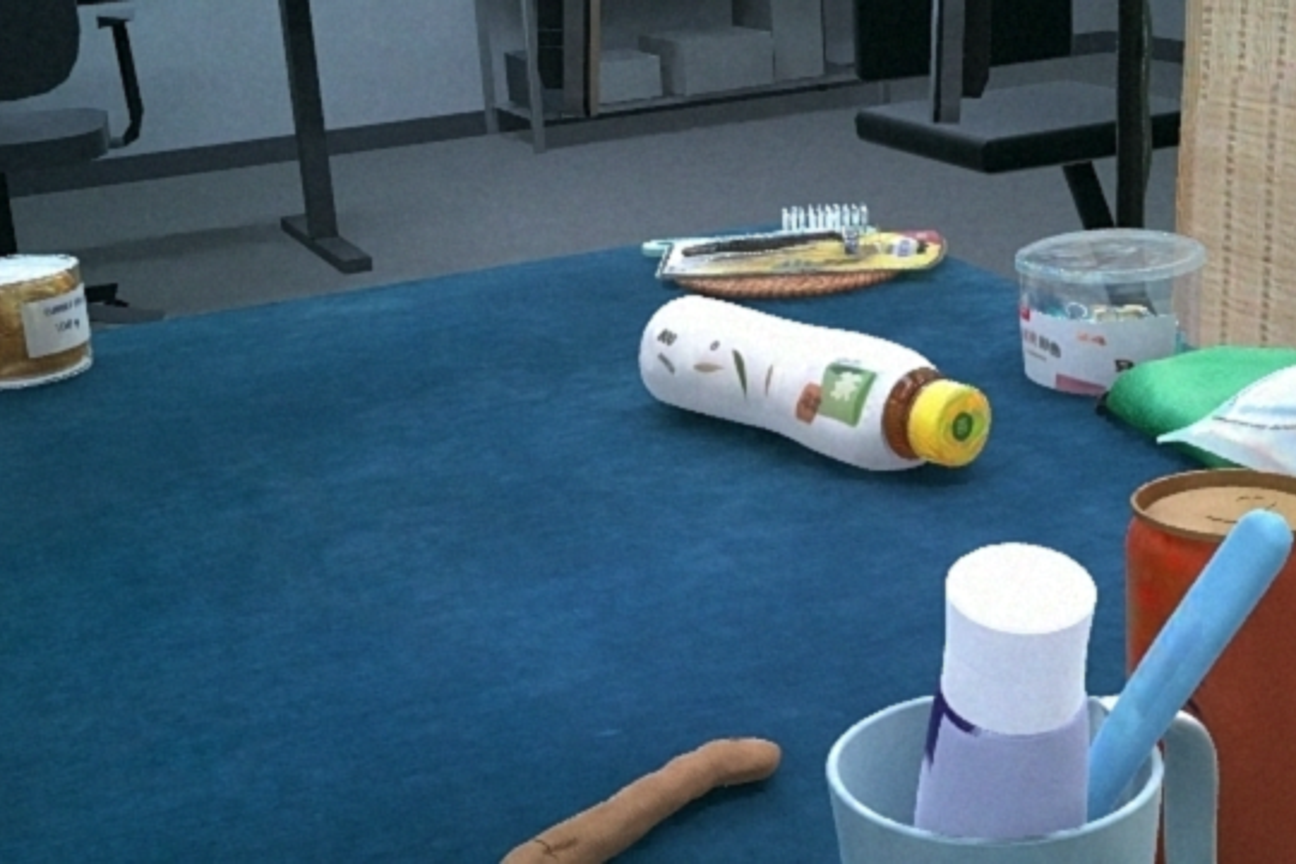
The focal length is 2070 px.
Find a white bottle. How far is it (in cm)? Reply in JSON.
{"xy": [774, 385], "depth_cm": 105.6}
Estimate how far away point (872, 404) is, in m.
1.008
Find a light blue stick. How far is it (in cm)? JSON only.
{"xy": [1124, 738], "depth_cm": 50.0}
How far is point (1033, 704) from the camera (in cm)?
44.8
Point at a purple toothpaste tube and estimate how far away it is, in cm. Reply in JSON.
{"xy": [963, 788], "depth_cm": 46.3}
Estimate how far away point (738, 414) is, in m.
1.096
